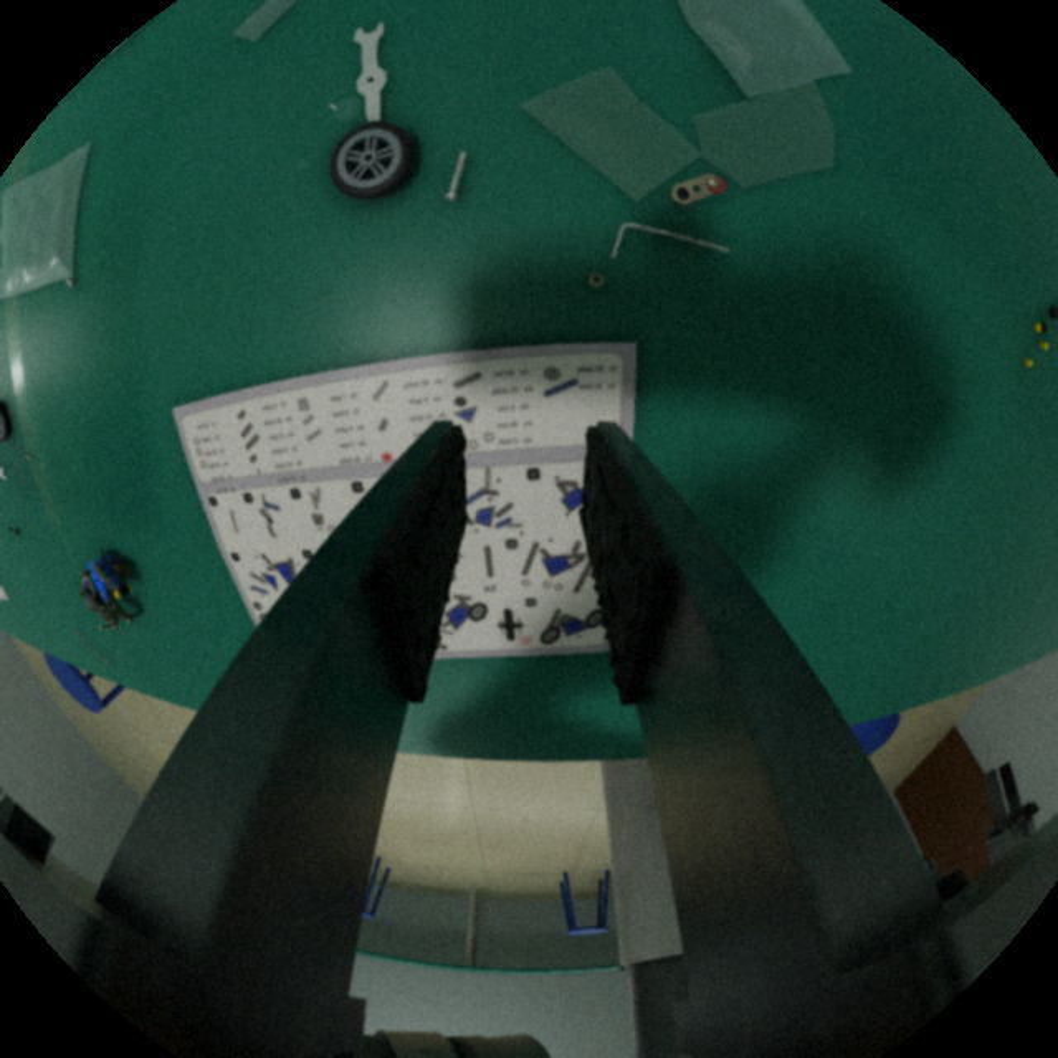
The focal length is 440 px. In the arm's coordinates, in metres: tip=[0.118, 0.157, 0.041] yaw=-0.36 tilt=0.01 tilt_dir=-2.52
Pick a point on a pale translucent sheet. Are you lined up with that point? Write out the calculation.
Pale translucent sheet: pixel (597, 114)
Going straight down, the gripper lands at: (527, 389)
Error right in the picture: about 0.027 m
Error up in the picture: about 0.121 m
Picture right, in the arm's axes = (cos(yaw), sin(yaw)) = (cos(-0.36), sin(-0.36)) = (0.936, -0.352)
Picture up, in the arm's axes = (-sin(yaw), cos(yaw)) = (0.352, 0.936)
Move = error right * picture right + error up * picture up = 0.027 * (0.936, -0.352) + 0.121 * (0.352, 0.936) = (0.068, 0.104) m
Goal = tip + move = (0.118, 0.157) + (0.068, 0.104) = (0.186, 0.261) m
Length of the move = sqrt(0.068^2 + 0.104^2) = 0.124 m
Lined up (within 0.02 m)? 0.124 >= 0.02, so no
